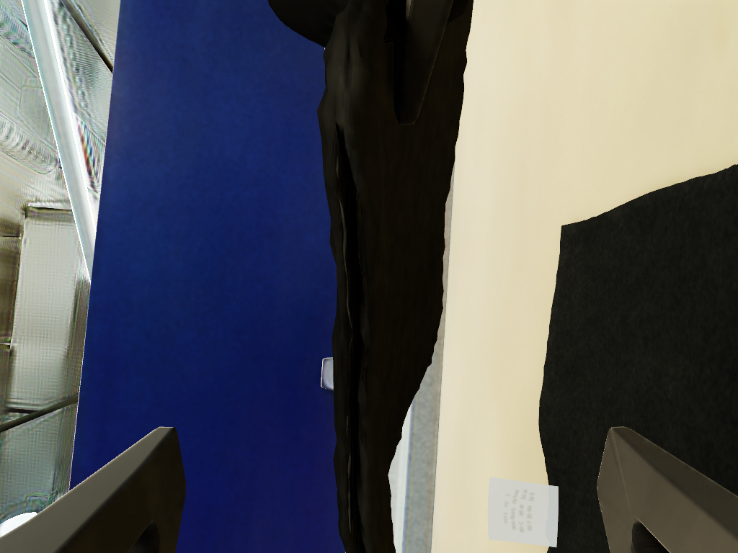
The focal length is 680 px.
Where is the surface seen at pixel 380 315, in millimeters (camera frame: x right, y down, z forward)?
(2, 5, 97)

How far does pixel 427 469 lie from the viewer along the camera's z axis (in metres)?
0.756

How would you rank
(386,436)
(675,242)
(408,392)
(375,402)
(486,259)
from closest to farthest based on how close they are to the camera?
(375,402) → (386,436) → (408,392) → (675,242) → (486,259)

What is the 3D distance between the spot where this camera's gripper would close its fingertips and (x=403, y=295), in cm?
10.6

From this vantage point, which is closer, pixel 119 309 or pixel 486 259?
pixel 486 259

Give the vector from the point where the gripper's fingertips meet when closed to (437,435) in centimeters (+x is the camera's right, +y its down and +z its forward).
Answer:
(7.3, 14.7, 64.6)

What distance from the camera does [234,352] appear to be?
0.773m

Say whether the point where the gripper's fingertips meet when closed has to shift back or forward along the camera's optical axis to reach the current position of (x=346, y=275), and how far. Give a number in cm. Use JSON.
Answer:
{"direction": "back", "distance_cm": 2.3}

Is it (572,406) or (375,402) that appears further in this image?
(572,406)

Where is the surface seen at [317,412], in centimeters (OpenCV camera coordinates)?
(-5.9, 15.6, 78.3)

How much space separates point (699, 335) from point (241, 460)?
1.916 ft

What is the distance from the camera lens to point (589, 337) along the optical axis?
0.389m

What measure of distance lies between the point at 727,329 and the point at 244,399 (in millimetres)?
588

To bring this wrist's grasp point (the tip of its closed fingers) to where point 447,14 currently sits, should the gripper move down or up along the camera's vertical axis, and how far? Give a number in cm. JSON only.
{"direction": "up", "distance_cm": 7.4}

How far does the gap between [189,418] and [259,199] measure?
0.259 m

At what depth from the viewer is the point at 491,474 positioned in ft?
1.837

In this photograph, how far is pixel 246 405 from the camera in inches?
30.34

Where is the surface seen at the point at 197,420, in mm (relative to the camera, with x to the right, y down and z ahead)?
(-190, 160, 761)

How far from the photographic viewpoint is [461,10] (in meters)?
0.127

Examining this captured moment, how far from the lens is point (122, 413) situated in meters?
0.748

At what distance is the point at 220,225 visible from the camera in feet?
2.558

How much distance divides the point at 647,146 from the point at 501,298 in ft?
0.788

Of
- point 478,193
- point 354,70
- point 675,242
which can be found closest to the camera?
point 354,70

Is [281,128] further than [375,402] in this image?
Yes

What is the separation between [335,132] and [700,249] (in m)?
0.256

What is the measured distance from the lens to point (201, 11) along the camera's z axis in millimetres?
792

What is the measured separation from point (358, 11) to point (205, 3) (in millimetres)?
781
